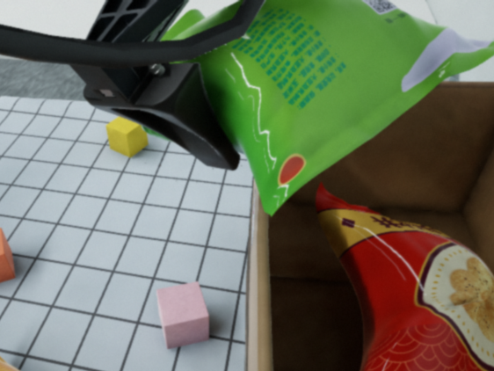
From the viewpoint of this photo, the light pink cube at (186, 316) is thirty-six centimetres away.
The real-world width of the light pink cube at (186, 316) is close to four centimetres.
